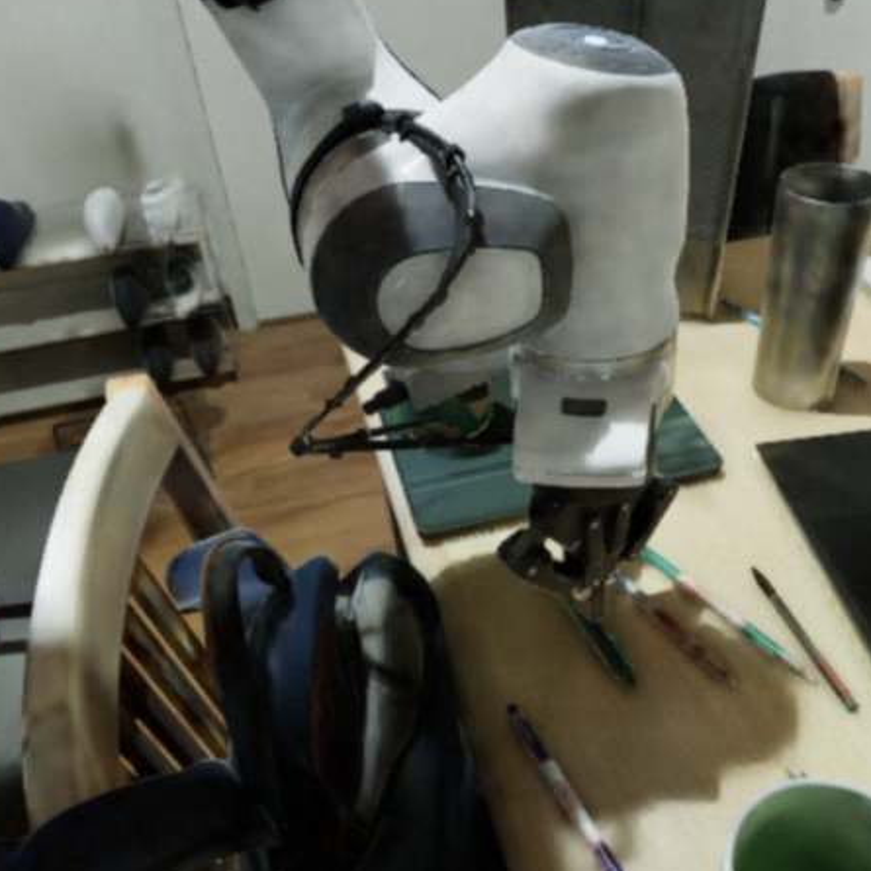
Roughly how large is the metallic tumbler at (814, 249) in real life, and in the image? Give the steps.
Real span ≈ 20.2 cm
Opposite edges: (776, 407), (836, 164)
Span in pixels = √((836 - 776)² + (407 - 164)²) = 250 px
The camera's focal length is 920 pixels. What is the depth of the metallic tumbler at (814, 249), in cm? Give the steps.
Depth = focal length · real span / span in pixels = 920 · 20.2 / 250 = 74.3 cm
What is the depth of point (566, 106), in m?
0.362
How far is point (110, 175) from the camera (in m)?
2.108
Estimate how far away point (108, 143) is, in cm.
206.6
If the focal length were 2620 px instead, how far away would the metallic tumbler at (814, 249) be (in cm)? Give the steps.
Depth = focal length · real span / span in pixels = 2620 · 20.2 / 250 = 211.7 cm
